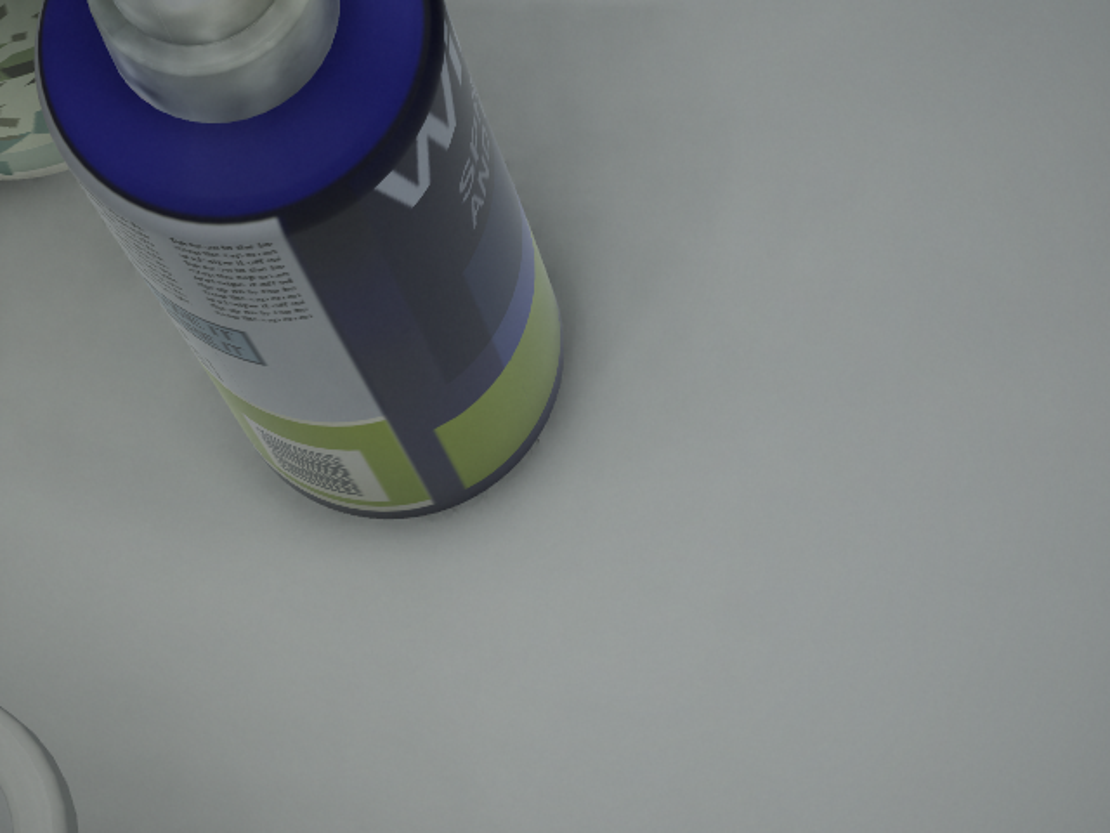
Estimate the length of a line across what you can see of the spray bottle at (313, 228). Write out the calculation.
True span ≈ 5.1 cm
Edges: (151, 290), (502, 158)
Span in pixels = sqrt((502 - 151)^2 + (290 - 158)^2) = 375 px
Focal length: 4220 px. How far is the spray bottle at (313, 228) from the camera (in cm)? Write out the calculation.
Depth = focal length * true span / span in pixels = 4220 * 5.1 / 375 = 57.4 cm
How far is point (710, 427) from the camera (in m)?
0.63
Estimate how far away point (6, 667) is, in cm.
63.2
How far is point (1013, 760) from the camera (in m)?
0.61
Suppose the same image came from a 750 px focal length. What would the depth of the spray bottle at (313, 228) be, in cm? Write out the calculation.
Depth = focal length * true span / span in pixels = 750 * 5.1 / 375 = 10.2 cm
